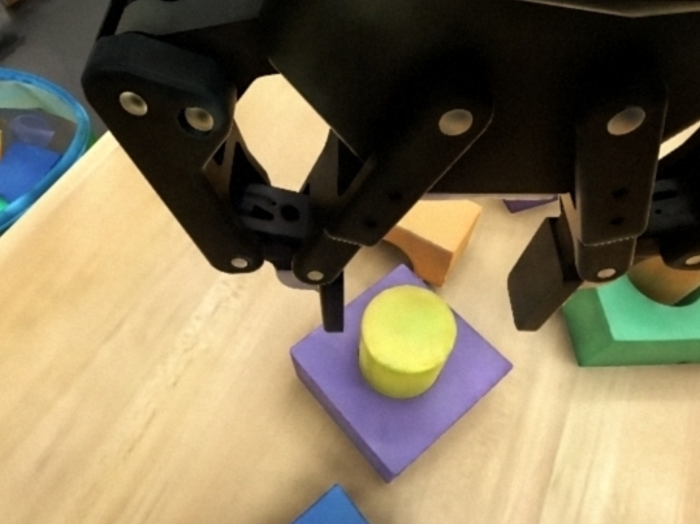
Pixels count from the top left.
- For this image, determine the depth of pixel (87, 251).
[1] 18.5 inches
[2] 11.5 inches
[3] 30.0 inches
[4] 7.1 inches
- 2
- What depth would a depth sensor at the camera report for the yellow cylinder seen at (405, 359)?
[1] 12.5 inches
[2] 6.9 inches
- 2
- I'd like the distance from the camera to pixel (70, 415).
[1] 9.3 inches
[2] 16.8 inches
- 1
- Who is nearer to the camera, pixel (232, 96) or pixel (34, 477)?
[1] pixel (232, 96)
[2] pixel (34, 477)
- 1
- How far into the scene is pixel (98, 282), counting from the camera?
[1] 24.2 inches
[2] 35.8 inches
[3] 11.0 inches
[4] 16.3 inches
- 3
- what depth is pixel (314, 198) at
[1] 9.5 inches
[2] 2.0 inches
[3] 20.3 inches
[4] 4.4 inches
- 4
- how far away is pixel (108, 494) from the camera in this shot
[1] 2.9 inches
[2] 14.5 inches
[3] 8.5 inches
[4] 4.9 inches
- 3
